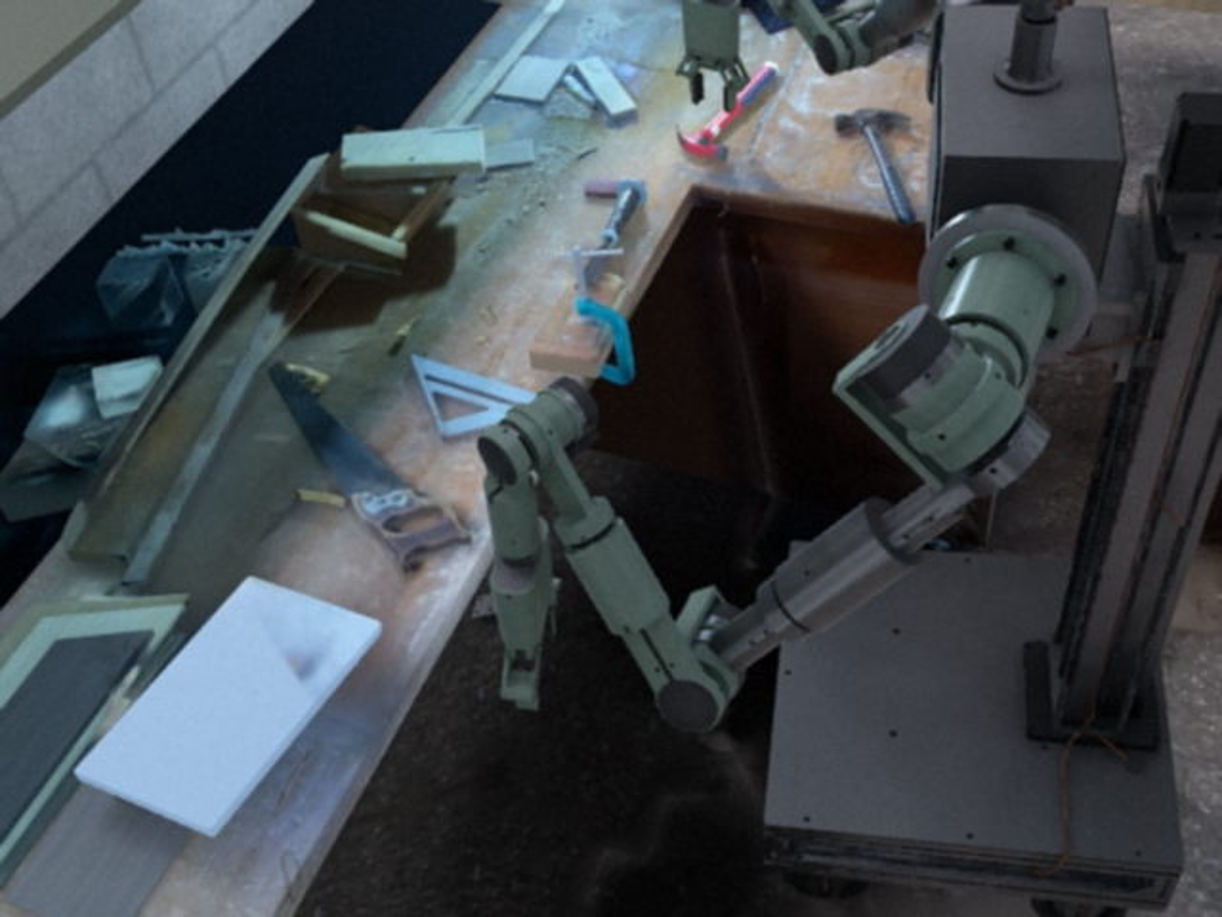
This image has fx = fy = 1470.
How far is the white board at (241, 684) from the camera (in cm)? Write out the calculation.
Physical size ≈ 30.7 cm
Edges: (140, 807), (313, 598)
Size in pixels = √((313 − 140)² + (807 − 598)²) = 271 px
Distance from the camera = focal length × physical size ÷ size in pixels = 1470 × 30.7 ÷ 271 = 166.5 cm
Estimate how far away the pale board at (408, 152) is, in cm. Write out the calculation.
Physical size ≈ 22.9 cm
Edges: (342, 155), (484, 149)
Size in pixels = √((484 − 342)² + (155 − 149)²) = 142 px
Distance from the camera = focal length × physical size ÷ size in pixels = 1470 × 22.9 ÷ 142 = 237.1 cm
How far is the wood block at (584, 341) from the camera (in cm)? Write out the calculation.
Physical size ≈ 10.8 cm
Edges: (546, 319), (608, 355)
Size in pixels = √((608 − 546)² + (355 − 319)²) = 72 px
Distance from the camera = focal length × physical size ÷ size in pixels = 1470 × 10.8 ÷ 72 = 220.5 cm
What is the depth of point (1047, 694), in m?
2.195
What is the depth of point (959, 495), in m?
1.258
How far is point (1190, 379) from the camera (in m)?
1.664
